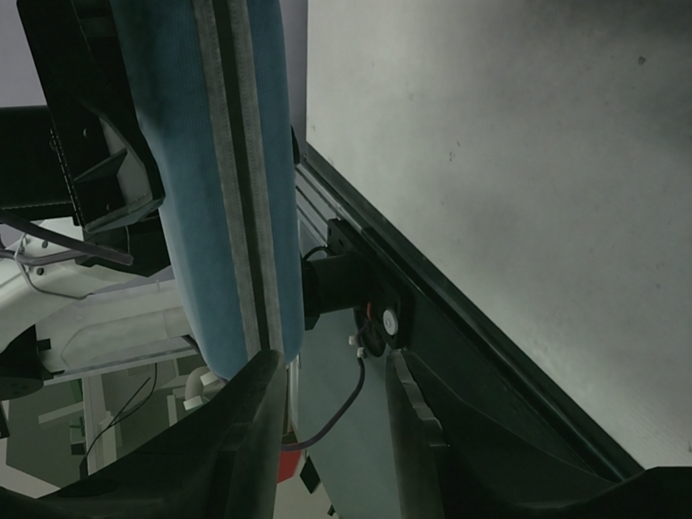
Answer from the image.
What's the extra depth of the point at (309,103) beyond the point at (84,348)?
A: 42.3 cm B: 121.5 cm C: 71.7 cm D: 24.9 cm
D

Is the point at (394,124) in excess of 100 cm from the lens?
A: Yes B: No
B

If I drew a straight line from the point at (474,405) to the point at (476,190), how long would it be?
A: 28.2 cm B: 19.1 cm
B

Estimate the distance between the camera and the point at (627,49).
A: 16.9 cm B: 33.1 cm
B

